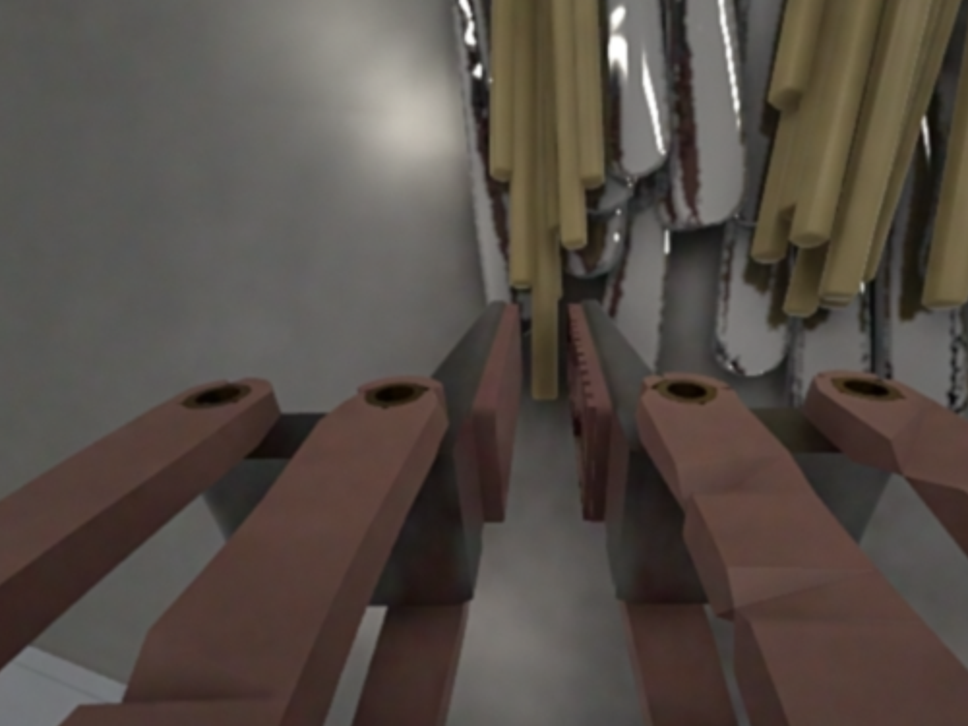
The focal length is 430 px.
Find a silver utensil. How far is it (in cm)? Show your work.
Location: (697, 47)
Edge pixels: (666, 19), (735, 16)
Span in pixels = √((735 - 666)² + (19 - 16)²) = 69 px
True span ≈ 1.5 cm
Distance = focal length · true span / span in pixels = 430 · 1.5 / 69 = 9.3 cm
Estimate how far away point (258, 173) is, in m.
0.151
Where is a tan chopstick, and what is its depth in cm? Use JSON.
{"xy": [548, 279], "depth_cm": 11.2}
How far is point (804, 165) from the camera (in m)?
0.085
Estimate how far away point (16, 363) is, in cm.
19.0
